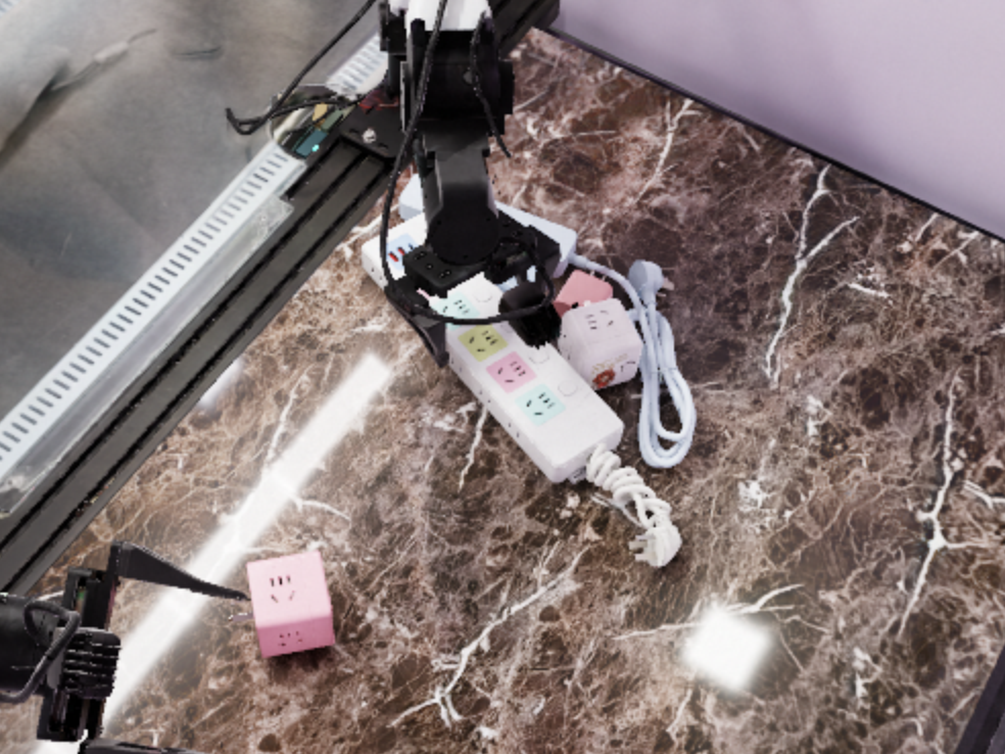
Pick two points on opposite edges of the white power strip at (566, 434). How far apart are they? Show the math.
Physical size ~ 8.0 cm
Endpoints: (535, 463), (602, 402)
Apparent size = sqrt((602 - 535)**2 + (463 - 402)**2) = 91 px
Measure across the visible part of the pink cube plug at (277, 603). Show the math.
Physical size ~ 7.8 cm
Endpoints: (270, 560), (287, 653)
Apparent size = sqrt((287 - 270)**2 + (653 - 560)**2) = 95 px
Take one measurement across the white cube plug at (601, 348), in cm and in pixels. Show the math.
Physical size ~ 7.8 cm
Endpoints: (580, 306), (618, 382)
Apparent size = sqrt((618 - 580)**2 + (382 - 306)**2) = 85 px
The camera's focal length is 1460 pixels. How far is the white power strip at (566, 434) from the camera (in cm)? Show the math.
Depth = focal length * physical size / apparent size = 1460 * 8.0 / 91 = 128.4 cm
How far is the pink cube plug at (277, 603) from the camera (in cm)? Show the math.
Depth = focal length * physical size / apparent size = 1460 * 7.8 / 95 = 119.9 cm
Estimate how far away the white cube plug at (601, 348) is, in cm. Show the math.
Depth = focal length * physical size / apparent size = 1460 * 7.8 / 85 = 134.0 cm
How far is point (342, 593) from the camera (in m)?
1.21
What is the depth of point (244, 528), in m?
1.23
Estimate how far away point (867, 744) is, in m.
1.16
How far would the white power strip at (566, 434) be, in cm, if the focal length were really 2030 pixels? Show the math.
Depth = focal length * physical size / apparent size = 2030 * 8.0 / 91 = 178.5 cm
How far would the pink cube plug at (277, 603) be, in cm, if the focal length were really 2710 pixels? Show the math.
Depth = focal length * physical size / apparent size = 2710 * 7.8 / 95 = 222.5 cm
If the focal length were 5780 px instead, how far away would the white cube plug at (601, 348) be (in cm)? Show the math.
Depth = focal length * physical size / apparent size = 5780 * 7.8 / 85 = 530.4 cm
